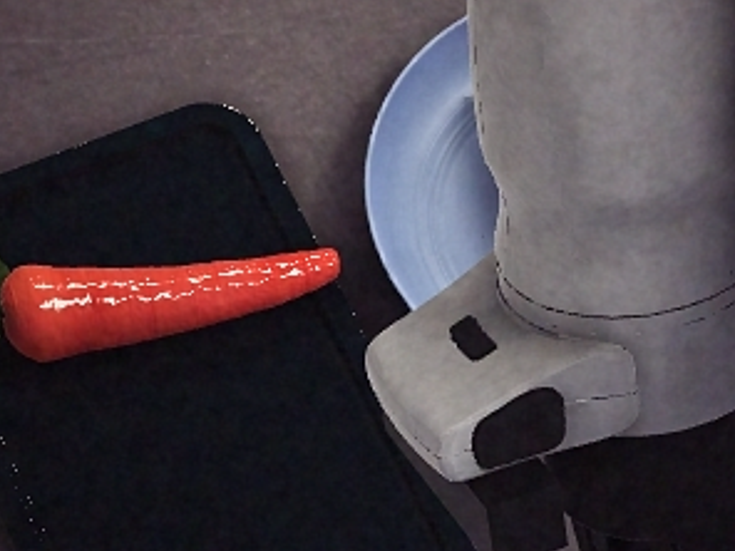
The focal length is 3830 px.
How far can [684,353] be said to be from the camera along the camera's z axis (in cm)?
118.6

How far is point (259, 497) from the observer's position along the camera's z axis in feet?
4.923

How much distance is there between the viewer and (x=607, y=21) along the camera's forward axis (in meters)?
1.124

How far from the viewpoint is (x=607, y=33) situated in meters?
1.125

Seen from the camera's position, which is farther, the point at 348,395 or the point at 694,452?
the point at 348,395

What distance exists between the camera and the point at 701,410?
47.21 inches

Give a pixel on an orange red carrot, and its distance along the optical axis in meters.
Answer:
(98,296), 1.504 meters

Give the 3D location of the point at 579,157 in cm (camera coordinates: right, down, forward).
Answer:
(6.4, -3.5, 114.7)

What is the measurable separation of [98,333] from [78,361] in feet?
0.082

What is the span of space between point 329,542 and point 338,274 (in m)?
0.121

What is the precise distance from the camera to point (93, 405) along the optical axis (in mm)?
1517

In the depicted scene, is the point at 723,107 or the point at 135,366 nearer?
the point at 723,107

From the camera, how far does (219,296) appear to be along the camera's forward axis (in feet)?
4.979

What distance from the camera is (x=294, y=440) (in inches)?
59.57

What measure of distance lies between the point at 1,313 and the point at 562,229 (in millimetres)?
395

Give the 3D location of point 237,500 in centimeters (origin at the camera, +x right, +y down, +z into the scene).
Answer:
(-5.1, 8.8, 150.0)

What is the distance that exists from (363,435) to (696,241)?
0.366 meters

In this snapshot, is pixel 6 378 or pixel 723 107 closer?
pixel 723 107
